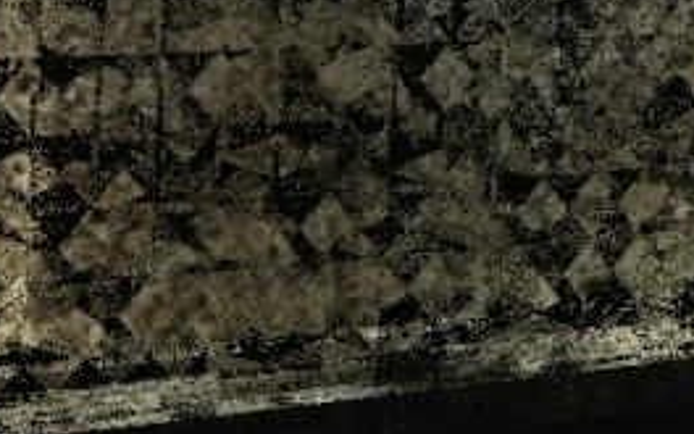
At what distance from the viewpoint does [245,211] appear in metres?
0.98

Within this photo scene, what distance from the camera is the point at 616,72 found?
1049 mm

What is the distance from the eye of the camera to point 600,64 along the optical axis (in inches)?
41.11

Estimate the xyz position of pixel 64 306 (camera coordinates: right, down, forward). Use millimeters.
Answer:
(-105, 33, 950)

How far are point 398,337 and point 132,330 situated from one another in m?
0.11

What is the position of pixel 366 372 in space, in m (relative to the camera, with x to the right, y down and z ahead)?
(0.008, 0.061, 0.999)

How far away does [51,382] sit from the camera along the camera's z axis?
37.07 inches

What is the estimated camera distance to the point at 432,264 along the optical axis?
3.369 ft

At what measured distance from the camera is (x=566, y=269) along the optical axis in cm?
106.1

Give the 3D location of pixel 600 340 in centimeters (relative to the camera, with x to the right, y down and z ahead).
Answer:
(11.1, 5.4, 109.7)

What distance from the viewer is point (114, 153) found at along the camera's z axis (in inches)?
36.33

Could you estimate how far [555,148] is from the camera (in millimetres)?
1018

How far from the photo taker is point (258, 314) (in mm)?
992
